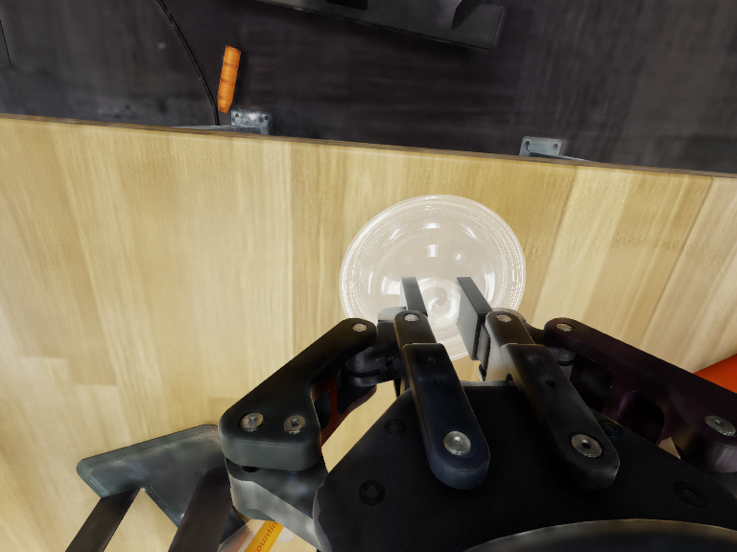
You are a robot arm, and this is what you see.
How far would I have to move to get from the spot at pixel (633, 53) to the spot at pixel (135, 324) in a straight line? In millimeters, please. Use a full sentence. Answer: The real-world distance between the spot at pixel (633, 53) and the spot at pixel (135, 324) is approximately 1054 mm.
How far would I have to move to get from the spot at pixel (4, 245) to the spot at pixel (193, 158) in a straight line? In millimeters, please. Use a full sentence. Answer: The real-world distance between the spot at pixel (4, 245) and the spot at pixel (193, 158) is approximately 114 mm.
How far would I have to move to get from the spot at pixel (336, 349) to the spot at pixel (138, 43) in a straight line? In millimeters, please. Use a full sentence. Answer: The real-world distance between the spot at pixel (336, 349) and the spot at pixel (138, 43) is approximately 986 mm.
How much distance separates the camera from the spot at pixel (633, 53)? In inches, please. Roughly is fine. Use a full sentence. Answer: The spot at pixel (633, 53) appears at a camera distance of 31 in.
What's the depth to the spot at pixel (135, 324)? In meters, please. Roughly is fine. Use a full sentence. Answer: From the lens, the spot at pixel (135, 324) is about 0.20 m away.
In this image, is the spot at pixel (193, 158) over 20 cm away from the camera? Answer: No.
